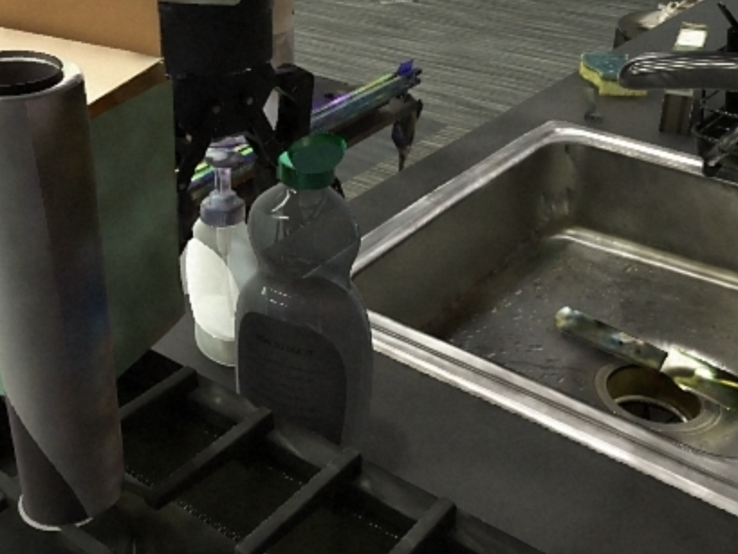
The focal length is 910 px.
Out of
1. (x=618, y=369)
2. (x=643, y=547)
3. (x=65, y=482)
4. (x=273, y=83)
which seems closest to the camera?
(x=65, y=482)

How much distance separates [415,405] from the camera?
0.666 metres

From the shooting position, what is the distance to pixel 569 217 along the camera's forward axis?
1.160 metres

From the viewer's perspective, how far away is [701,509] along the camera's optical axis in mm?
591

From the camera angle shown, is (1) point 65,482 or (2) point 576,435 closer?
(1) point 65,482

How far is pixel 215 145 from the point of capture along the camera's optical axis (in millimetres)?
1186

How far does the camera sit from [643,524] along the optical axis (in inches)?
22.76

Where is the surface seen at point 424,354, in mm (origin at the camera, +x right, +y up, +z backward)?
(43, -59, -708)

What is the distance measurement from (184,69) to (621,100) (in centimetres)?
82.7

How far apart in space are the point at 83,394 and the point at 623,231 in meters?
0.871

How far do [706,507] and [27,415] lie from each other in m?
0.424

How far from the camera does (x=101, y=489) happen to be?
1.357 feet

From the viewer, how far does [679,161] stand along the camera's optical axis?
1.063m

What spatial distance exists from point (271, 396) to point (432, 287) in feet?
1.485

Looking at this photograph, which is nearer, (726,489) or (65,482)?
(65,482)

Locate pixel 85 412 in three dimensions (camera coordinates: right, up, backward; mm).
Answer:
(-120, -57, -384)

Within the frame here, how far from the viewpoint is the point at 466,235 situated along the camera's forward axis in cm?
99.8
